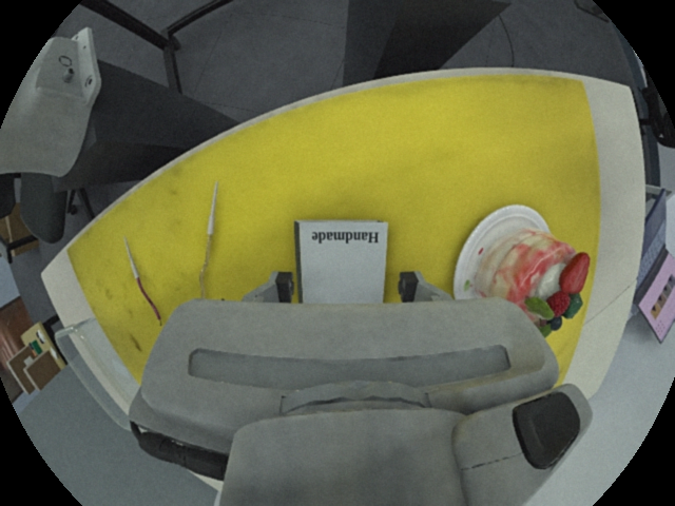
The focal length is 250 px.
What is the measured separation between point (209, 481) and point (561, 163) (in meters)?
0.997

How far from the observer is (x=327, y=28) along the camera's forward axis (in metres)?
0.743

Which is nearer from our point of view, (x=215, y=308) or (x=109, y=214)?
(x=215, y=308)

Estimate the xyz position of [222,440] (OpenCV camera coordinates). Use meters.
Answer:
(-0.044, 0.071, 0.068)

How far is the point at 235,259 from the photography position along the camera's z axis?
0.200 m

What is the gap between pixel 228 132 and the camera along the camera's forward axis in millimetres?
189

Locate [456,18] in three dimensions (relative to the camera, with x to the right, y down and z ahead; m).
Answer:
(0.140, -0.277, 0.173)

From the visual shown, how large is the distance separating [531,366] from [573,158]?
0.249 m

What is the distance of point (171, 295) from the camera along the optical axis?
211 millimetres

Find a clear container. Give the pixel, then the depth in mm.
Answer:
[87,362], 252 mm

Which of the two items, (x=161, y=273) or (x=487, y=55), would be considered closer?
(x=161, y=273)

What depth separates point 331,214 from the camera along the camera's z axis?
0.620ft

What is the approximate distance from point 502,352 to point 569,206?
22.2 cm

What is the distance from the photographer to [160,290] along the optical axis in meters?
0.209

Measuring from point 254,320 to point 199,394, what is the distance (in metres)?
0.046

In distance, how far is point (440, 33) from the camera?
8.38 inches

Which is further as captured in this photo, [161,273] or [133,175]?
[133,175]

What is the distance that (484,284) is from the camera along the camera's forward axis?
176 mm
